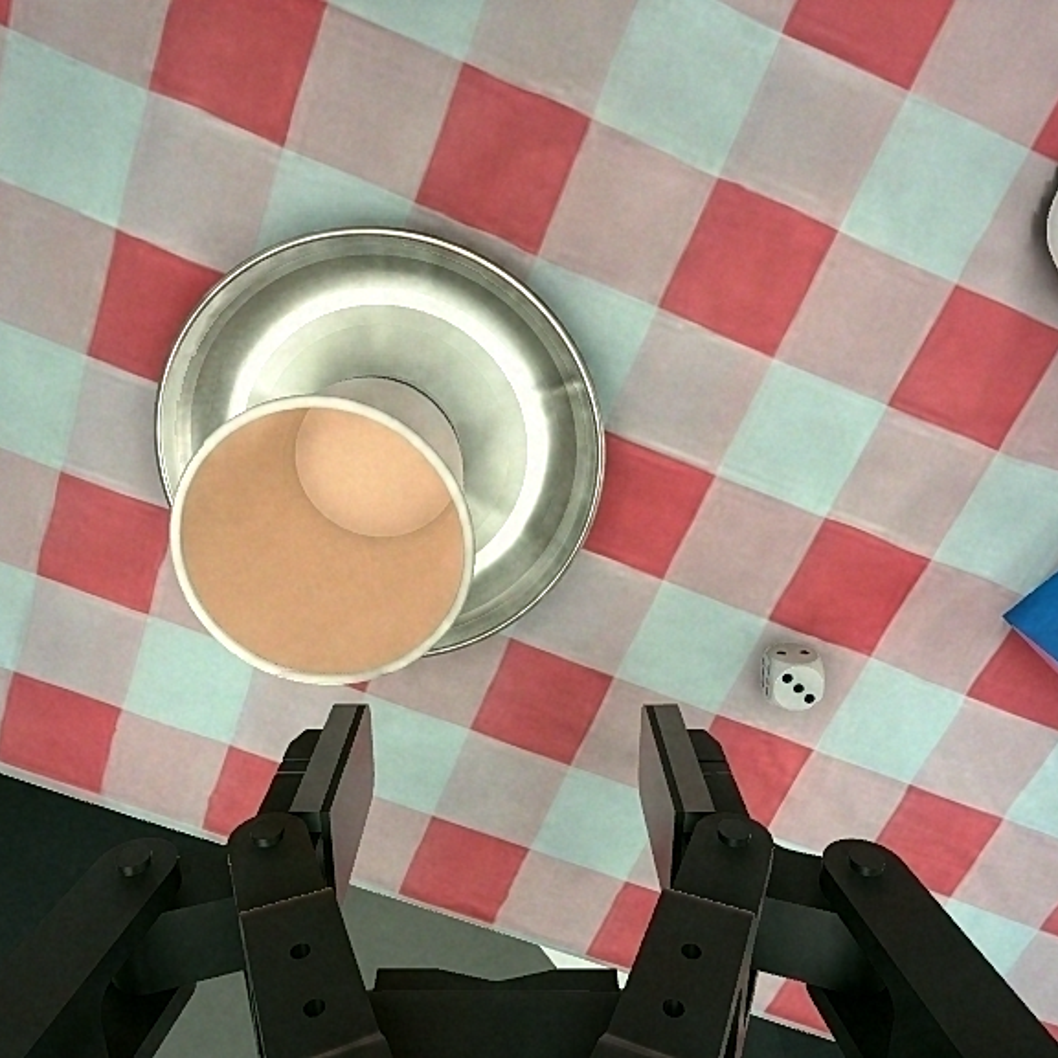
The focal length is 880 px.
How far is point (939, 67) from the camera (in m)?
0.248
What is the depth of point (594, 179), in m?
0.259
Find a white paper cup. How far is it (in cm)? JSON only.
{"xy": [353, 577], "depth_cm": 26.2}
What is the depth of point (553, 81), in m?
0.251
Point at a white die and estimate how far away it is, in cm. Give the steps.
Position in the image: (794, 664)
Endpoints: (792, 642), (792, 710)
Span in pixels = 710 - 642 = 68 px
True span ≈ 2.3 cm
Depth = focal length * true span / span in pixels = 880 * 2.3 / 68 = 29.8 cm
